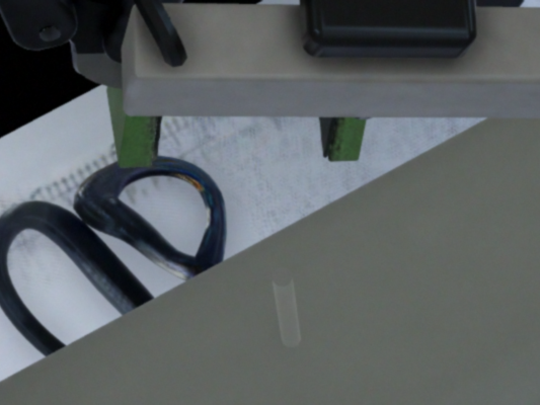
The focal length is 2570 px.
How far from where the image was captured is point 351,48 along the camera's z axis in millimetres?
409

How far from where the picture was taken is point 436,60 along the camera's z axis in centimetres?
41.8

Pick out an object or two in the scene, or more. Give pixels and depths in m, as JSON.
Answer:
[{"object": "black scissors", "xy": [91, 263], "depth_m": 0.926}]

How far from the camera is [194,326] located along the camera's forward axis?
2.158 feet

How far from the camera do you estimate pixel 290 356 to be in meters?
0.65

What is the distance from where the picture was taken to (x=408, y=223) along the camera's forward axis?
664mm

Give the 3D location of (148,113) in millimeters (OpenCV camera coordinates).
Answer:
(-20, -15, 427)

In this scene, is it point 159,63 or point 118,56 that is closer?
point 159,63

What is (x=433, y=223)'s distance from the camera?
66.4cm

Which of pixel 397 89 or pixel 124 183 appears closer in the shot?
pixel 397 89

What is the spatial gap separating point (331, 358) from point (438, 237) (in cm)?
4.3

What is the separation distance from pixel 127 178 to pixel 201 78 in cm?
53.1

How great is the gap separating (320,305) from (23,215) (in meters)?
0.30

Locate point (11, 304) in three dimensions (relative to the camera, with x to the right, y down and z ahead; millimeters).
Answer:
(-93, 37, 925)

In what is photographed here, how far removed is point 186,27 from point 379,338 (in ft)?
0.83

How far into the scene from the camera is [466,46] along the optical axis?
411mm

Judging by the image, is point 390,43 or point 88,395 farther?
point 88,395

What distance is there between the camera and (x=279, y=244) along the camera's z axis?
66.9 cm
